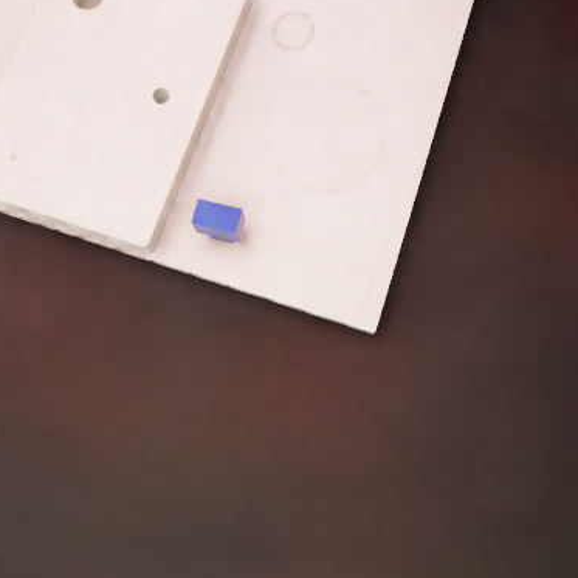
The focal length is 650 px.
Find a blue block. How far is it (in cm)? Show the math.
Position in the image: (231, 217)
Edge pixels: (192, 215), (243, 227)
Size in the image = √((243 - 192)² + (227 - 215)²) = 52 px
Actual size ≈ 2.3 cm
Depth = focal length × actual size / size in the image = 650 × 2.3 / 52 = 28.7 cm
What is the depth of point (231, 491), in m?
0.289
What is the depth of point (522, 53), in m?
0.339
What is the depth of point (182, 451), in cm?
29.5
